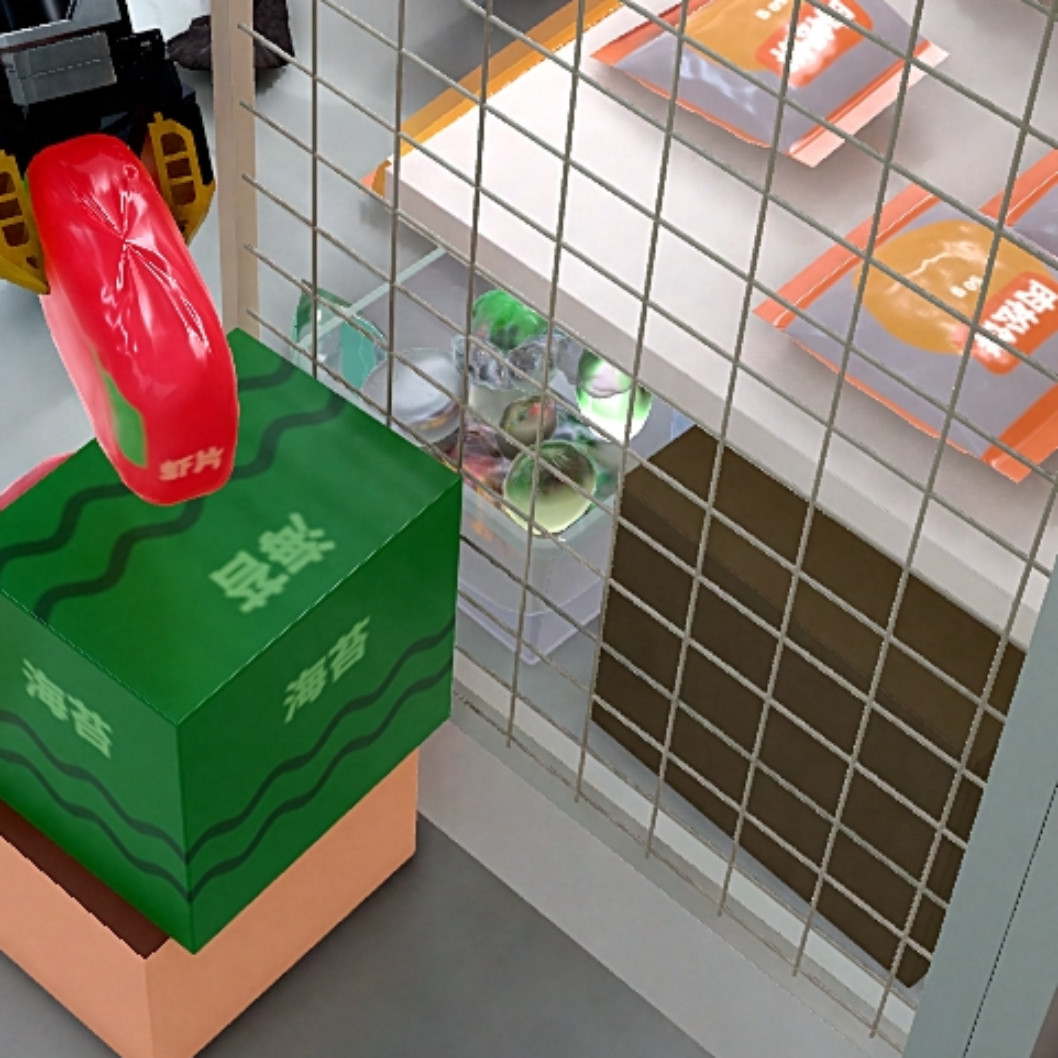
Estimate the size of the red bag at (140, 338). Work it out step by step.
True span ≈ 17.6 cm
Edge pixels: (55, 145), (209, 492)
Span in pixels = sqrt((209 - 55)^2 + (492 - 145)^2) = 380 px
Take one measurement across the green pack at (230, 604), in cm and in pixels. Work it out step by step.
True span ≈ 28.8 cm
Edge pixels: (13, 808), (407, 440)
Span in pixels = sqrt((407 - 13)^2 + (808 - 440)^2) = 539 px
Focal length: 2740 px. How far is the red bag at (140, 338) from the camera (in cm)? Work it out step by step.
Depth = focal length * true span / span in pixels = 2740 * 17.6 / 380 = 126.9 cm
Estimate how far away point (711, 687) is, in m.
1.382
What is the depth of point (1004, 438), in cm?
117.3
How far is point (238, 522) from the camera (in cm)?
131.8
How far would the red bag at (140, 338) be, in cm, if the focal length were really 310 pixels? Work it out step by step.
Depth = focal length * true span / span in pixels = 310 * 17.6 / 380 = 14.4 cm
